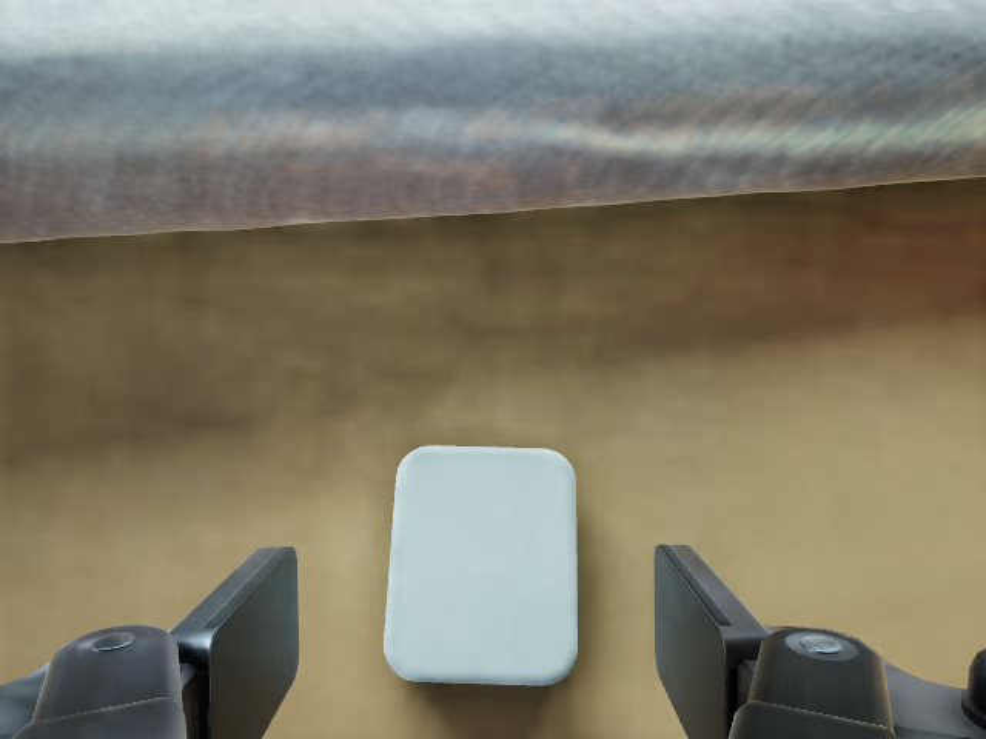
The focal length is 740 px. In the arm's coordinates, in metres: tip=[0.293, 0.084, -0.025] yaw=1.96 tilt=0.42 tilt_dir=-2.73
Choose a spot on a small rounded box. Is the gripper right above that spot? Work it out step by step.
Small rounded box: pixel (515, 521)
Spot straight below the gripper: (481, 609)
Offset right in the image ~ 0.008 m
Offset up in the image ~ 0.019 m
Image right, in the arm's axes = (cos(yaw), sin(yaw)) = (cos(1.96), sin(1.96)) = (-0.379, 0.925)
Image up, in the arm's axes = (-sin(yaw), cos(yaw)) = (-0.925, -0.379)
Move = offset right * image right + offset up * image up = 0.008 * (-0.379, 0.925) + 0.019 * (-0.925, -0.379) = (-0.021, 0.000) m
New position = tip + move = (0.293, 0.084) + (-0.021, 0.000) = (0.272, 0.084) m
Length of the move = sqrt((-0.021)**2 + 0.000**2) = 0.021 m
Lined up (within 0.02 m)? 0.021 >= 0.02, so no
